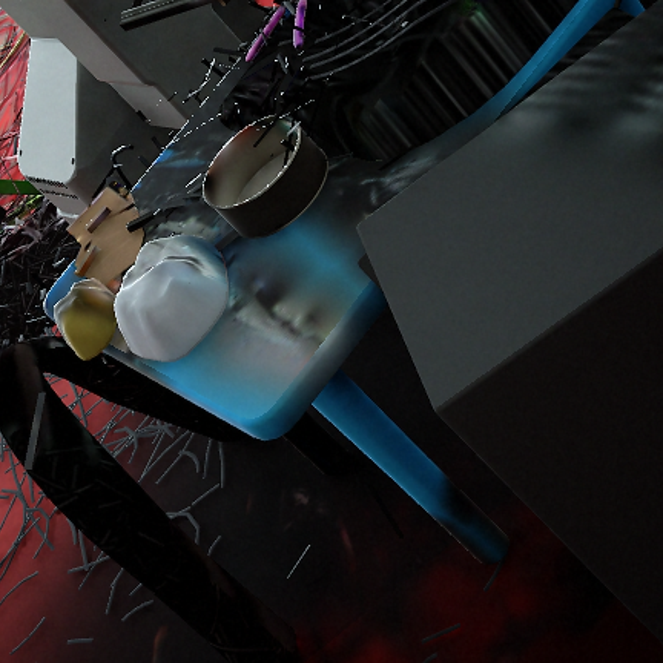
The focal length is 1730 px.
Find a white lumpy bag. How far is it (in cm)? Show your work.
Position in the image: (183, 307)
Edges: (136, 355), (207, 239)
Size in the image = √((207 − 136)² + (355 − 239)²) = 136 px
Physical size ≈ 17.5 cm
Distance from the camera = focal length × physical size / size in the image = 1730 × 17.5 / 136 = 222.6 cm
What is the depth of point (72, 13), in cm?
263.8
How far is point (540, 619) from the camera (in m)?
2.193
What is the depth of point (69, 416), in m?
2.276
